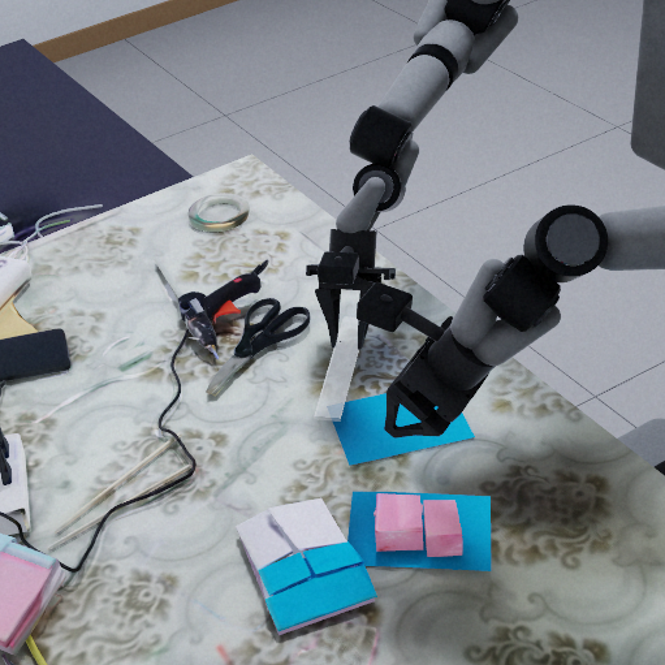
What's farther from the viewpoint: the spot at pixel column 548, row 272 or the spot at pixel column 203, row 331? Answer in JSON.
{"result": "spot at pixel column 203, row 331"}
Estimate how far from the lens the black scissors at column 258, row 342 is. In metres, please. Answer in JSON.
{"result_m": 1.56}
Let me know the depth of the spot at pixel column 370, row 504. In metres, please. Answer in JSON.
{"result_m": 1.34}
